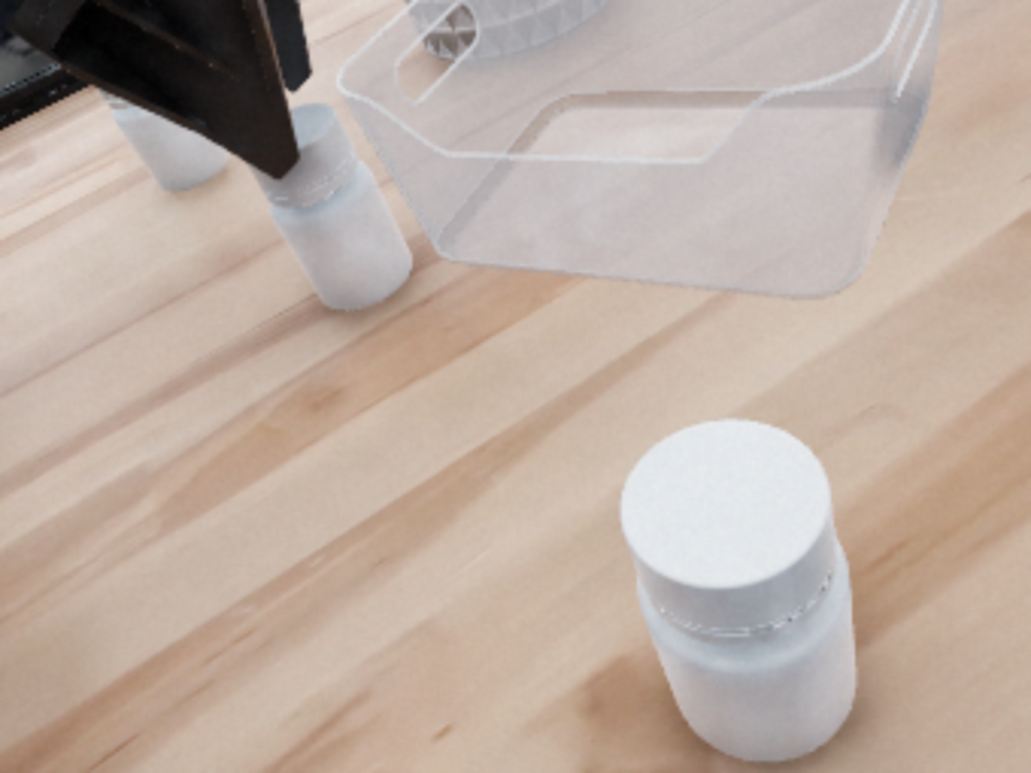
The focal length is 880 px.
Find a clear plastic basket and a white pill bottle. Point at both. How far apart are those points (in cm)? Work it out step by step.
Clear plastic basket: pixel (744, 98), depth ≈ 38.2 cm
White pill bottle: pixel (332, 237), depth ≈ 33.4 cm
Difference in the image plane ≈ 18.1 cm
Depth difference = 38.2 − 33.4 = 4.8 cm
Straight-line distance = √(difference in the image plane² + depth difference²) = √(18.1² + 4.8²) = 18.7 cm
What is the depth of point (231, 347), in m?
0.368
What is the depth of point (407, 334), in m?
0.340
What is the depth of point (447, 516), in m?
0.271
